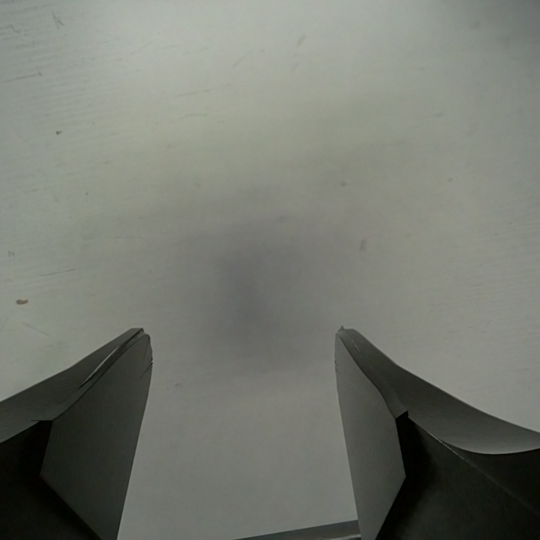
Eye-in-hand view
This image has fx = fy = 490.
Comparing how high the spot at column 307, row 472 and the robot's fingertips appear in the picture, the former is lower.
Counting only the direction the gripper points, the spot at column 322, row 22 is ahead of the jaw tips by 170 millimeters.
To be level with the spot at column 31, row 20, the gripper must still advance 171 millimeters.
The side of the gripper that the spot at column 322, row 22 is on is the right.
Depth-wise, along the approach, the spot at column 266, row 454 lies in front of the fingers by 42 millimeters.
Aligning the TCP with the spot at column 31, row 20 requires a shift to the left.
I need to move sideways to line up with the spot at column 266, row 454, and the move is 8 millimeters right.
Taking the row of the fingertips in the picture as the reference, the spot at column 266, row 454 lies below it.
